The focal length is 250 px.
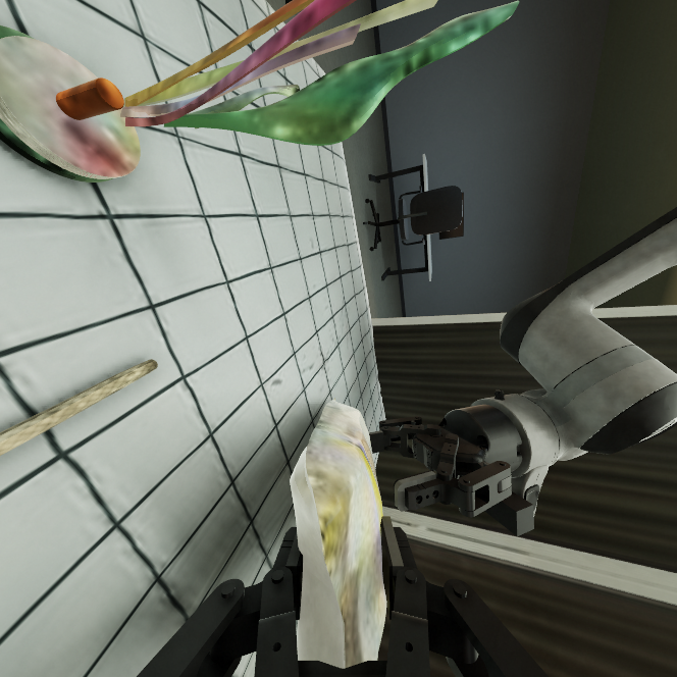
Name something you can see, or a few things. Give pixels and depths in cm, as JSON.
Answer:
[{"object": "rope", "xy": [7, 443], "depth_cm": 7.9}]

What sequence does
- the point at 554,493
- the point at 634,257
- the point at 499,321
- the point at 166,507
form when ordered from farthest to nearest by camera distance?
the point at 499,321
the point at 554,493
the point at 634,257
the point at 166,507

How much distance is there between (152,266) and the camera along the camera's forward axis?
121 millimetres

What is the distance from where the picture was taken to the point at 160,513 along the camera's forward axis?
12.7 centimetres

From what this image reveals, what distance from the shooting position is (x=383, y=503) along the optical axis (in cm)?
69.3

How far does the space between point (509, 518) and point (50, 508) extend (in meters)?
0.345

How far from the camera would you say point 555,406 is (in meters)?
0.284

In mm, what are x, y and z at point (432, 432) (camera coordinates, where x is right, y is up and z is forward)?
(109, -103, 285)

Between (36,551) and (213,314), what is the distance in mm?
107

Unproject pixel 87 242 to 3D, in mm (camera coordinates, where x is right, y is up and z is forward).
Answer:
(-95, 38, 99)

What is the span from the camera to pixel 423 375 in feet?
2.389

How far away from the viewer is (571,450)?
28.4 centimetres

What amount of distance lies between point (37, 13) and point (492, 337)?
0.809 metres

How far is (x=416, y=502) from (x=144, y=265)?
0.779 ft

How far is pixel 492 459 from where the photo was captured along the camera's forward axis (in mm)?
250

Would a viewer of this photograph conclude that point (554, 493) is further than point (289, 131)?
Yes

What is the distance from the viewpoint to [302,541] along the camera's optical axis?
12.5 cm

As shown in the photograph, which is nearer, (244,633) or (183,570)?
(244,633)
